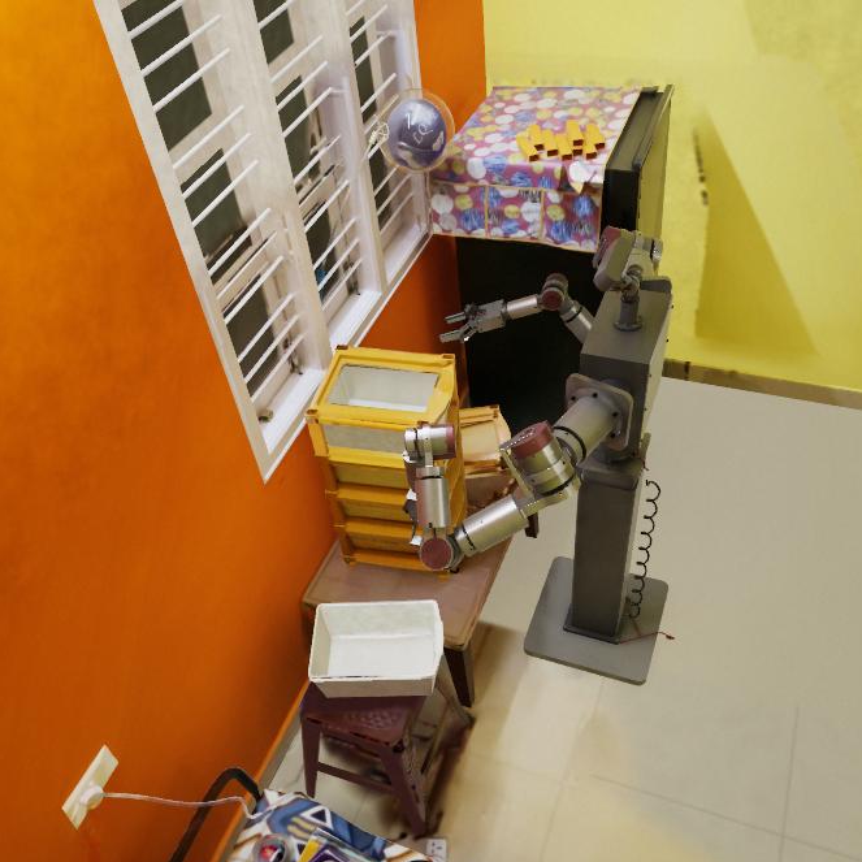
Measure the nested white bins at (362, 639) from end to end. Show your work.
Physical span ≈ 35.9 cm
Edge pixels: (312, 641), (443, 637)
Span in the image = sqrt((443 - 312)^2 + (641 - 637)^2) = 131 px
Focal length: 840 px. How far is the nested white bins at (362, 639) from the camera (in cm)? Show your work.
Depth = focal length * physical span / span in the image = 840 * 35.9 / 131 = 230.2 cm
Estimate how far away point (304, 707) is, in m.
2.307
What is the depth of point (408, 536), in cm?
248.1
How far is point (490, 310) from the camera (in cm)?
244.9
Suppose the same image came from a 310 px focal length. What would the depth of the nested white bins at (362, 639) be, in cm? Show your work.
Depth = focal length * physical span / span in the image = 310 * 35.9 / 131 = 85.0 cm
